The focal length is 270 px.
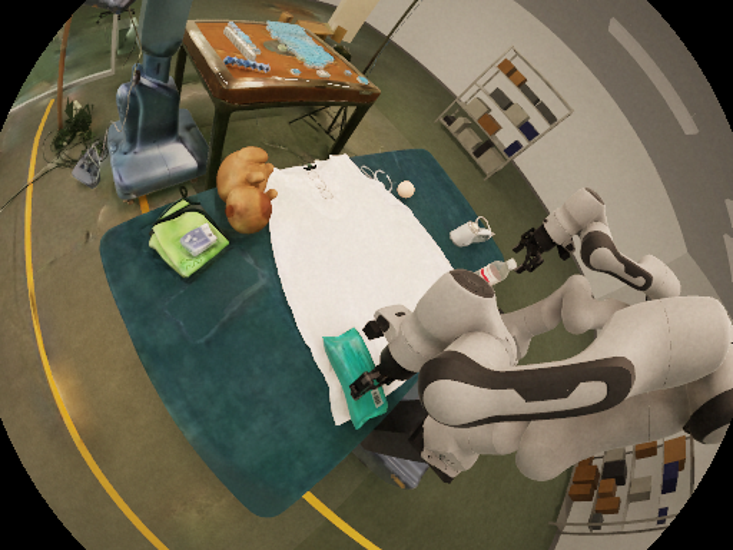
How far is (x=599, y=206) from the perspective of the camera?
486 millimetres

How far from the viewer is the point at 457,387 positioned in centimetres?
25.9

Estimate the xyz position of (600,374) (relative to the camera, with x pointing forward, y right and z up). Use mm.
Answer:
(176, 222, -94)

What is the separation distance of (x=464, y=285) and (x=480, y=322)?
0.058m

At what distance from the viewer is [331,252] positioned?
0.703 m

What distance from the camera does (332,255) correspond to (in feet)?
2.302

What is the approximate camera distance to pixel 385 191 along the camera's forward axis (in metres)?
0.919

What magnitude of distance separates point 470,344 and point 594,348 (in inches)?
6.01

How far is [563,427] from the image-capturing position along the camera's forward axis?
31.4 centimetres

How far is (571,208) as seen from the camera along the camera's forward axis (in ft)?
1.773

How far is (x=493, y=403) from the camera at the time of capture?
0.240 meters

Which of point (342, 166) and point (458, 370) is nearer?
point (458, 370)

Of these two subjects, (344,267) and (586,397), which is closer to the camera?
(586,397)

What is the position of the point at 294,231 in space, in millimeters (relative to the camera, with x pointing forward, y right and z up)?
(665, -184, 111)

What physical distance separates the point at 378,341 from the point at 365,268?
20.3cm

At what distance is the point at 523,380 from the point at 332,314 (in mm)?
473

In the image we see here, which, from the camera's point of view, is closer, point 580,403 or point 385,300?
point 580,403
